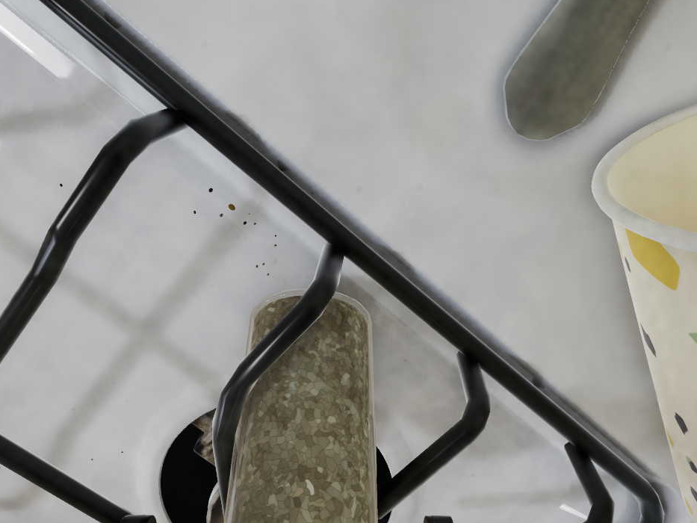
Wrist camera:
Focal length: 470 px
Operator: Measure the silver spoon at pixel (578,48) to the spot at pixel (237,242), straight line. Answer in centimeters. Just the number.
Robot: 11.5
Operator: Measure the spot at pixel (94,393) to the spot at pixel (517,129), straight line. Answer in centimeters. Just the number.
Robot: 18.0
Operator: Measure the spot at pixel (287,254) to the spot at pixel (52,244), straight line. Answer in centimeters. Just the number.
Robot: 7.5
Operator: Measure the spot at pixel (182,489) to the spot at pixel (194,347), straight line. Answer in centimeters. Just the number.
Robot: 14.1
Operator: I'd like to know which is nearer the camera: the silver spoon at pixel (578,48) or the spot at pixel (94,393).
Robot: silver spoon at pixel (578,48)
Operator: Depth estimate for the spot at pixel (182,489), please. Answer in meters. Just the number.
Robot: 0.266
